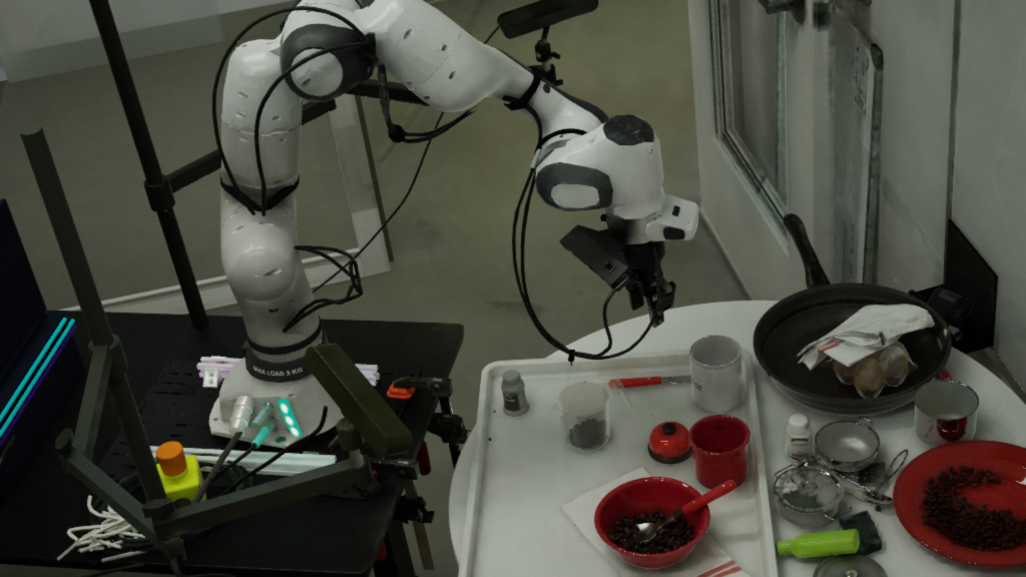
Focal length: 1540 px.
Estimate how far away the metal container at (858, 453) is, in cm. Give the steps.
Physical size ≈ 9.6 cm
Edge pixels: (816, 449), (879, 443)
Size in the image = √((879 - 816)² + (449 - 443)²) = 63 px
Depth = focal length · physical size / size in the image = 1540 · 9.6 / 63 = 234.7 cm
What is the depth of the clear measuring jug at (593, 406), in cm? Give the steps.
Physical size ≈ 9.9 cm
Edge pixels: (581, 381), (608, 439)
Size in the image = √((608 - 581)² + (439 - 381)²) = 64 px
Depth = focal length · physical size / size in the image = 1540 · 9.9 / 64 = 238.2 cm
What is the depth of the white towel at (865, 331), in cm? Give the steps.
Physical size ≈ 20.5 cm
Edge pixels: (803, 362), (918, 306)
Size in the image = √((918 - 803)² + (362 - 306)²) = 128 px
Depth = focal length · physical size / size in the image = 1540 · 20.5 / 128 = 246.6 cm
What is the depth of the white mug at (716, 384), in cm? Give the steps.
Physical size ≈ 12.4 cm
Edge pixels: (715, 335), (718, 413)
Size in the image = √((718 - 715)² + (413 - 335)²) = 78 px
Depth = focal length · physical size / size in the image = 1540 · 12.4 / 78 = 244.8 cm
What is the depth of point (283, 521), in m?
2.28
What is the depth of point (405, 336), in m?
2.64
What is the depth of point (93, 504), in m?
2.33
